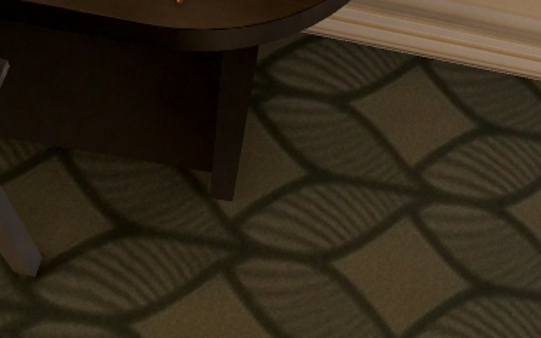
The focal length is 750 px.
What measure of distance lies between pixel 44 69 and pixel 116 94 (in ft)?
0.42

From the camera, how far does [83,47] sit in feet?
4.16

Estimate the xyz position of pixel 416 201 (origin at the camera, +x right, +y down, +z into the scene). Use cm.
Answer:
(32.8, 7.4, 167.6)

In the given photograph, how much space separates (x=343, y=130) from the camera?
1.73 m

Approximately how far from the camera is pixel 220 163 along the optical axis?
1458 millimetres

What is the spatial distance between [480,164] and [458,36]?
30.4 centimetres

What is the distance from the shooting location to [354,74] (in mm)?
1800

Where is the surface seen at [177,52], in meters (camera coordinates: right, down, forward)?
(-0.149, -0.188, 1.239)

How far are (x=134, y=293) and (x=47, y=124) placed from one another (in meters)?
0.38

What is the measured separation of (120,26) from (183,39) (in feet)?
0.24

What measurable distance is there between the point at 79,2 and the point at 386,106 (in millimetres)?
1001

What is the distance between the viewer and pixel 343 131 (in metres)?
1.73

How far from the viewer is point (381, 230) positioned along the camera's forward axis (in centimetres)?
163.7

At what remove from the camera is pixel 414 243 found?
1.63 meters

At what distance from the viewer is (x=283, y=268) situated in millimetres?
1575

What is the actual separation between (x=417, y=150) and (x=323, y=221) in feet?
0.96

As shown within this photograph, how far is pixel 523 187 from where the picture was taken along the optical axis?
1722mm

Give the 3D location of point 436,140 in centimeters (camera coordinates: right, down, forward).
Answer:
(38.7, -6.6, 174.9)
